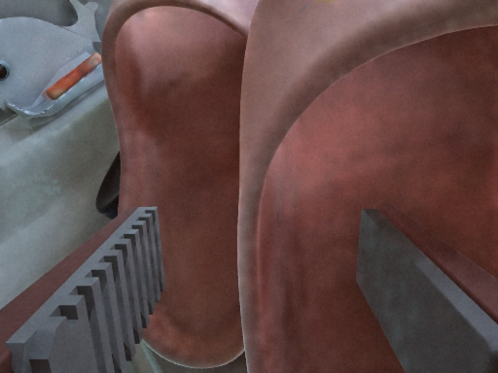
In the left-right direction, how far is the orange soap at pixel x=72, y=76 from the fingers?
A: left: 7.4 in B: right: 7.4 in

A

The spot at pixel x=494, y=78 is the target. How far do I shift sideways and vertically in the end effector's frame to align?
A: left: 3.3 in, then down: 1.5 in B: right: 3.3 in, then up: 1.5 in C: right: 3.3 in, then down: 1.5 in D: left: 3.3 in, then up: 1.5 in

B

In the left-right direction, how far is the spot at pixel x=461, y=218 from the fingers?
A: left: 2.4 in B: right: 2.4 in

B

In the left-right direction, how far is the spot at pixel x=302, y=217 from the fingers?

Right: 0.6 in

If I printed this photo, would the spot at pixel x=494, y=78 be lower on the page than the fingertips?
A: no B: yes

A

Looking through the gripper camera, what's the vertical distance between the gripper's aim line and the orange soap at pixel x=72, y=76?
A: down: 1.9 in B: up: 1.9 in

B

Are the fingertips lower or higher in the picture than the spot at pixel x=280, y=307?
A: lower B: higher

B

